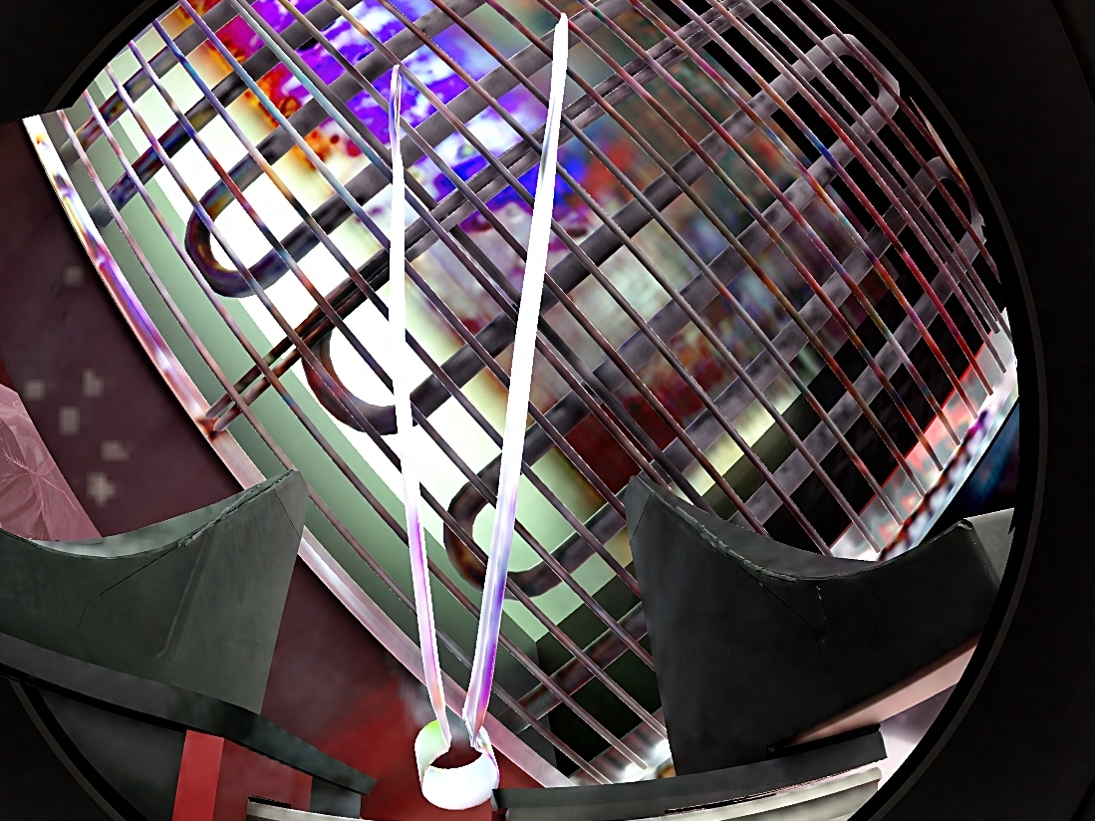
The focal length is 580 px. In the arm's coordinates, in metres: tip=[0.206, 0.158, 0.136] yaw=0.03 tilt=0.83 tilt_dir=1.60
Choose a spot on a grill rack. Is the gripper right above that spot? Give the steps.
Grill rack: pixel (936, 496)
Where the gripper would land: (482, 429)
Offset right in the image ≈ 0.205 m
Offset up in the image ≈ -0.027 m
Image right, in the arm's axes = (cos(yaw), sin(yaw)) = (cos(0.03), sin(0.03)) = (1.000, 0.030)
Image up, in the arm's axes = (-sin(yaw), cos(yaw)) = (-0.030, 1.000)
Move = offset right × image right + offset up × image up = 0.205 × (1.000, 0.030) + (-0.027) × (-0.030, 1.000) = (0.206, -0.021) m
Target = tip + move = (0.206, 0.158) + (0.206, -0.021) = (0.412, 0.137) m
Length of the move = √(0.206² + (-0.021)²) = 0.207 m
Lined up (within 0.02 m)? 0.207 ≥ 0.02, so no
